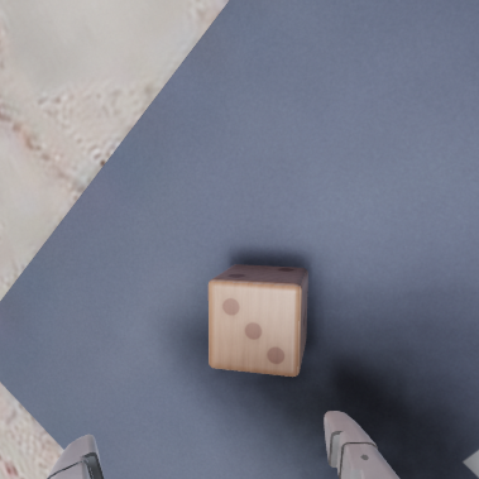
<question>need width of the wooden cube</question>
<answer>A gripper closing on the wooden cube needs an opening of about 3.2 cm.</answer>
